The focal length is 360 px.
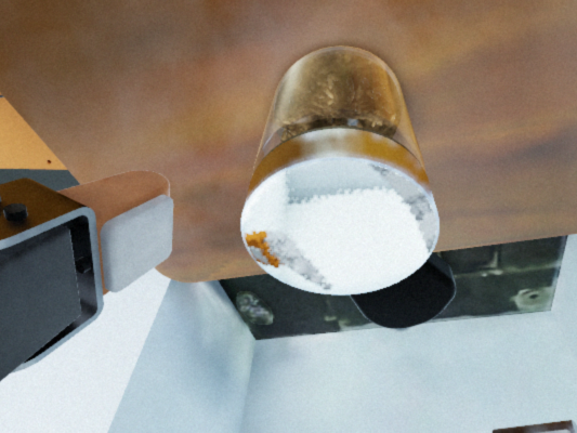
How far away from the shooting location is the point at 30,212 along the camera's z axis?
7.4cm

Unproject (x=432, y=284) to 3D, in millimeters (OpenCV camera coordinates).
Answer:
(532, 249, 1325)

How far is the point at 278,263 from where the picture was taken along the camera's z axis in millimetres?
163

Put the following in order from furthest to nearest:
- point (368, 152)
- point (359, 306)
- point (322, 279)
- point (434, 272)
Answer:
point (359, 306), point (434, 272), point (322, 279), point (368, 152)

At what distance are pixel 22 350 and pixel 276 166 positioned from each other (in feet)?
0.30

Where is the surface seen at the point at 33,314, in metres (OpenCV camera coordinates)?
(-0.055, 0.021, 0.076)

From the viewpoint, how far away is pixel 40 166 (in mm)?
835

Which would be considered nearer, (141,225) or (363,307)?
(141,225)

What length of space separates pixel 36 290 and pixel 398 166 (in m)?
0.11

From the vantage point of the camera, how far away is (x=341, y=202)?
134 millimetres

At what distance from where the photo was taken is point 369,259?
154mm

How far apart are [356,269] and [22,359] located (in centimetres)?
12.1

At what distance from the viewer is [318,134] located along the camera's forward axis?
0.442 ft

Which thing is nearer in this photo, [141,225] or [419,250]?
[141,225]

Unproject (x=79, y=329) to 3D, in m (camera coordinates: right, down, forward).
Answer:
(-0.055, 0.030, 0.093)

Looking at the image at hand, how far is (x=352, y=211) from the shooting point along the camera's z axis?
137 mm

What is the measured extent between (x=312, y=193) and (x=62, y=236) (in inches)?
3.21

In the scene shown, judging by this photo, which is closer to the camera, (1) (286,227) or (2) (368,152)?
(2) (368,152)

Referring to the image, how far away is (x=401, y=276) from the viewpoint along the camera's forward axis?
161 millimetres

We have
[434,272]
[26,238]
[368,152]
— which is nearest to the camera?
[26,238]

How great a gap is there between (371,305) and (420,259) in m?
1.38

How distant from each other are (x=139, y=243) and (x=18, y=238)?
31 millimetres

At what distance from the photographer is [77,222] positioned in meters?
0.08
